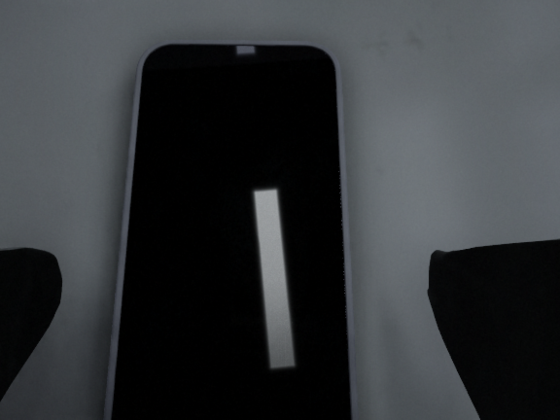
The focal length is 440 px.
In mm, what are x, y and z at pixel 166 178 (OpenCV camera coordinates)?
(-38, -11, 149)

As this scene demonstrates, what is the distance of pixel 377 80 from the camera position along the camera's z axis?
0.17m

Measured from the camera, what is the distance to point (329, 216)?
0.15 meters

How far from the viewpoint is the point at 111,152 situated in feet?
0.53

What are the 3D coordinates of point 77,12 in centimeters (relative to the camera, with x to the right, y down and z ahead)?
(-8.2, -8.0, 17.7)

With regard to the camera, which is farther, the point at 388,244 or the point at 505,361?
the point at 388,244

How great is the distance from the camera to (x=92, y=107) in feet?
0.55

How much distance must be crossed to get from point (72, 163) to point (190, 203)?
0.05 m

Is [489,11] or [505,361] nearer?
[505,361]

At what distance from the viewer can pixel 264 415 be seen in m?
0.13

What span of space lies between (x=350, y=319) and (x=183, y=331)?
0.170ft

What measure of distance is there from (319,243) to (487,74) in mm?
99

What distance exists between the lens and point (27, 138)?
0.530ft

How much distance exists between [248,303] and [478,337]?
0.07 metres

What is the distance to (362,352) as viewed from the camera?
0.15m

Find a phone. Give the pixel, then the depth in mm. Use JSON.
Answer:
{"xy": [233, 158], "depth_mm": 152}

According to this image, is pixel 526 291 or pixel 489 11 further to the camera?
pixel 489 11

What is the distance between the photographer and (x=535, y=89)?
176 millimetres
